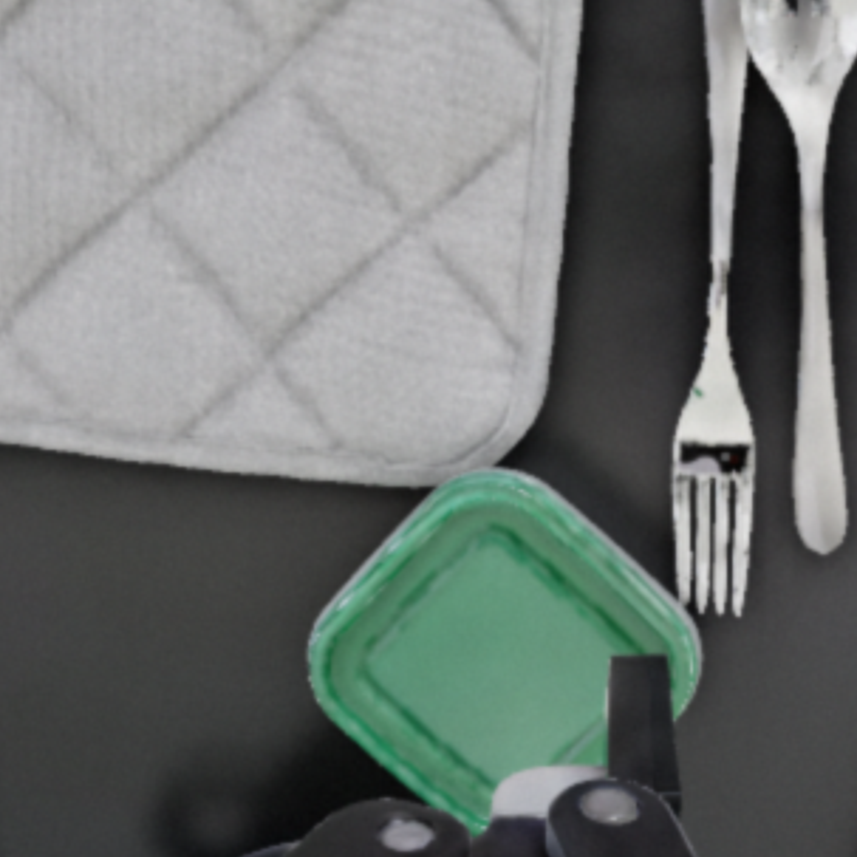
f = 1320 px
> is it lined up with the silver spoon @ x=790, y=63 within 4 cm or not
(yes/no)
no
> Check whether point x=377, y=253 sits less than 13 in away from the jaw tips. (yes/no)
yes
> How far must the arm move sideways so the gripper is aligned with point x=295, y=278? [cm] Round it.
11 cm to the left
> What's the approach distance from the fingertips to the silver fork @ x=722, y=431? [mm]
roughly 202 mm
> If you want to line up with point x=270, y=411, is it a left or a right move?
left
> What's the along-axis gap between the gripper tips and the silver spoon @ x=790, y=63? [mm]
roughly 204 mm
